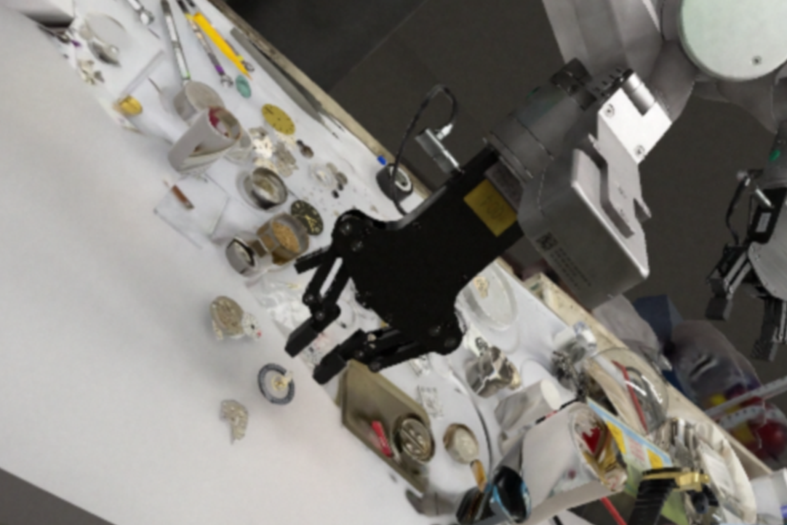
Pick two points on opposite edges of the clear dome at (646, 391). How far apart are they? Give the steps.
Real size ≈ 7.7 cm
Edges: (617, 347), (663, 417)
Size in the image = √((663 - 617)² + (417 - 347)²) = 84 px
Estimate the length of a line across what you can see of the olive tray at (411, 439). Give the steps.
Real size ≈ 7.8 cm
Edges: (342, 381), (431, 459)
Size in the image = √((431 - 342)² + (459 - 381)²) = 118 px
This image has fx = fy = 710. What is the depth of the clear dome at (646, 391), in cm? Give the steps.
Distance from the camera = focal length · real size / size in the image = 710 · 7.7 / 84 = 65.1 cm
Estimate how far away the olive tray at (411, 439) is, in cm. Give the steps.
Distance from the camera = focal length · real size / size in the image = 710 · 7.8 / 118 = 46.9 cm
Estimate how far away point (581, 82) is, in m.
0.334
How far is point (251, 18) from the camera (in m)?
0.832
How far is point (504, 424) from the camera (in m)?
0.562
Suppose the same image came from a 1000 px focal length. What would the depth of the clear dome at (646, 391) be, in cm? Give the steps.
Distance from the camera = focal length · real size / size in the image = 1000 · 7.7 / 84 = 91.7 cm
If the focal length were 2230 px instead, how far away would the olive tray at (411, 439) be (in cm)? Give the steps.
Distance from the camera = focal length · real size / size in the image = 2230 · 7.8 / 118 = 147.4 cm
